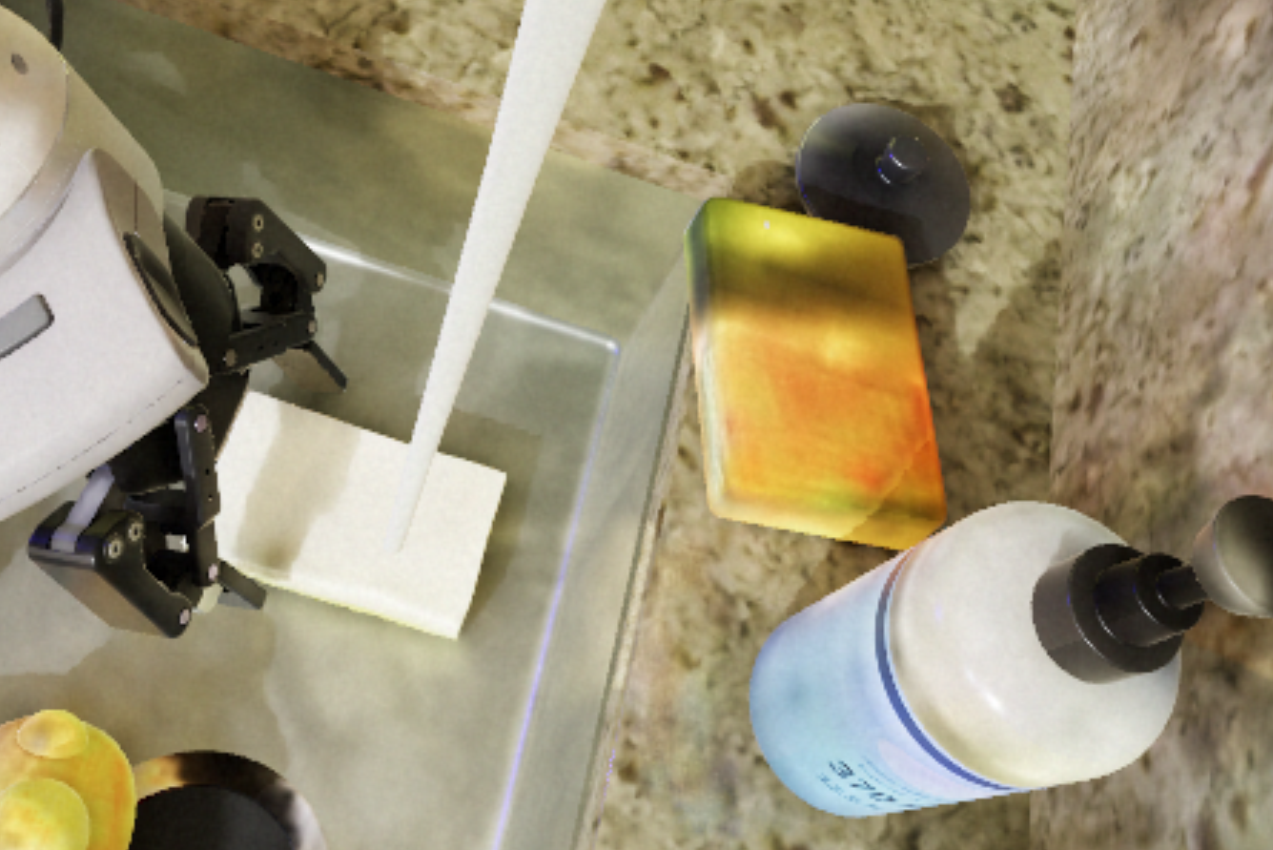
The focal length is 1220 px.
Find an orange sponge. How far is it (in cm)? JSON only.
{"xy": [859, 422], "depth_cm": 37.7}
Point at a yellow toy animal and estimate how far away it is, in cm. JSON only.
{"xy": [24, 782], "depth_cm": 39.5}
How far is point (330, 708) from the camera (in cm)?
47.9
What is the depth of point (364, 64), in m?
0.430
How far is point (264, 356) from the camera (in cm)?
43.6
